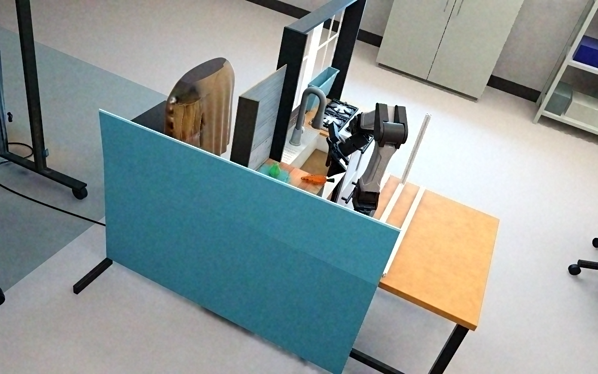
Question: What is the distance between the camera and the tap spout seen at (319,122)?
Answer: 6.8 feet

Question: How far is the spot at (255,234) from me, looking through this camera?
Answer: 5.8 feet

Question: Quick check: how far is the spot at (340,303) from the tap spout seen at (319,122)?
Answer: 2.4 feet

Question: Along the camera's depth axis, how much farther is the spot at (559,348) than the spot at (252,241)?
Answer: 1.8 feet

